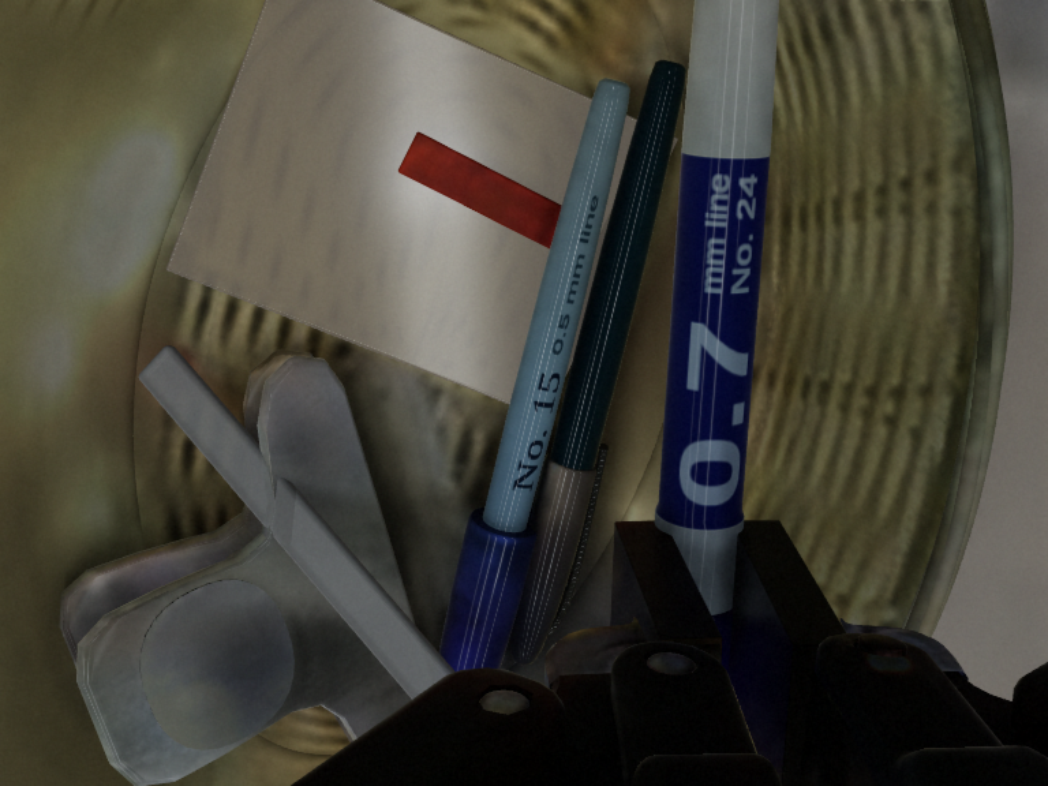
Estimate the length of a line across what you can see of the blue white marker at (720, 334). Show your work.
True size ≈ 1.1 cm
Edges: (670, 331), (755, 337)
Size in the image = sqrt((755 - 670)^2 + (337 - 331)^2) = 85 px
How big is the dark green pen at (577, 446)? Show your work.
True size ≈ 11.7 cm
Edges: (529, 664), (663, 60)
Size in the image = sqrt((663 - 529)^2 + (664 - 60)^2) = 619 px
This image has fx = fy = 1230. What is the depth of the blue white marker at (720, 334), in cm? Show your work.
Depth = focal length * true size / size in the image = 1230 * 1.1 / 85 = 15.9 cm
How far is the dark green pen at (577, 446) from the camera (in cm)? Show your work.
Depth = focal length * true size / size in the image = 1230 * 11.7 / 619 = 23.2 cm
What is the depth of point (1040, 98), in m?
0.228
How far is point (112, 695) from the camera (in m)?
0.204
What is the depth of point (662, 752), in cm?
10.9
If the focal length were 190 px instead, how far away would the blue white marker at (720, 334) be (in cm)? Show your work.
Depth = focal length * true size / size in the image = 190 * 1.1 / 85 = 2.5 cm
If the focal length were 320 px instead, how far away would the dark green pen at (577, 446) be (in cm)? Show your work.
Depth = focal length * true size / size in the image = 320 * 11.7 / 619 = 6.0 cm
